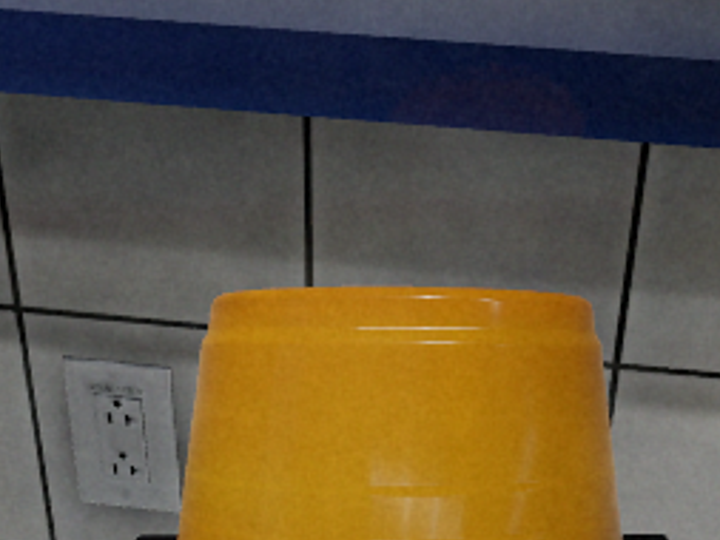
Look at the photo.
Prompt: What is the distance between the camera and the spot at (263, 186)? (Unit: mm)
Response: about 586 mm

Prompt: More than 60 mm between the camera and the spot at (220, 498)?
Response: yes

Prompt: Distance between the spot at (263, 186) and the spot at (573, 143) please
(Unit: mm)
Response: about 193 mm

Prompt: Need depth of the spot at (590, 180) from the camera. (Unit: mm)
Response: about 539 mm

